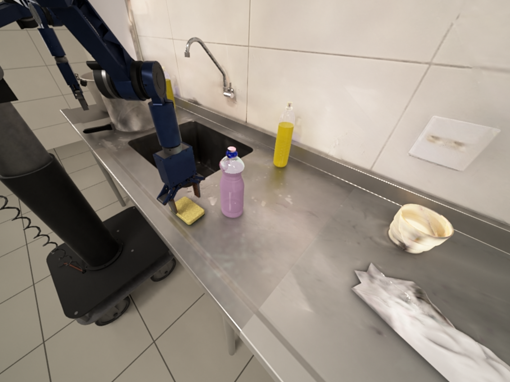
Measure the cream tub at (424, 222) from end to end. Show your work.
Actual size ≈ 12.4 cm
Endpoints: (410, 252), (431, 209)
Size in the image = √((431 - 410)² + (252 - 209)²) = 48 px
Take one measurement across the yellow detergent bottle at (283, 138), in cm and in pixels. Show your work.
Actual size ≈ 21.6 cm
Endpoints: (279, 166), (288, 110)
Size in the image = √((288 - 279)² + (166 - 110)²) = 57 px
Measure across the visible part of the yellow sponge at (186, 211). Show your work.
Actual size ≈ 6.5 cm
Endpoints: (180, 219), (194, 202)
Size in the image = √((194 - 180)² + (219 - 202)²) = 22 px
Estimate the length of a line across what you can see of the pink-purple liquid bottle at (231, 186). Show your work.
Actual size ≈ 6.7 cm
Endpoints: (219, 186), (244, 186)
Size in the image = 244 - 219 = 25 px
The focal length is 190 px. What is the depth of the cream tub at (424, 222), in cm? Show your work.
Depth = focal length × actual size / size in the image = 190 × 12.4 / 48 = 49.1 cm
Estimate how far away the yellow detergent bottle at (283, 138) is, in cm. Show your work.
Depth = focal length × actual size / size in the image = 190 × 21.6 / 57 = 72.0 cm
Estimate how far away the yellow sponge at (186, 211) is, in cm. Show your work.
Depth = focal length × actual size / size in the image = 190 × 6.5 / 22 = 56.1 cm
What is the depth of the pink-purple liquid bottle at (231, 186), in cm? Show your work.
Depth = focal length × actual size / size in the image = 190 × 6.7 / 25 = 50.9 cm
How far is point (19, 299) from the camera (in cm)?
119.9
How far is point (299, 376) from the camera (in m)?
0.309
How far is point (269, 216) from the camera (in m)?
0.576
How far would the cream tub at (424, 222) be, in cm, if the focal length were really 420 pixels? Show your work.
Depth = focal length × actual size / size in the image = 420 × 12.4 / 48 = 108.5 cm
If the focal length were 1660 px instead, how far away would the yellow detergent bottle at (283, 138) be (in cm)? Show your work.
Depth = focal length × actual size / size in the image = 1660 × 21.6 / 57 = 629.1 cm
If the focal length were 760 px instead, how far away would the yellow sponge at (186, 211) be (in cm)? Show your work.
Depth = focal length × actual size / size in the image = 760 × 6.5 / 22 = 224.5 cm
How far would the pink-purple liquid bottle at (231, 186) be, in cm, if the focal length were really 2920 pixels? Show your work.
Depth = focal length × actual size / size in the image = 2920 × 6.7 / 25 = 782.6 cm
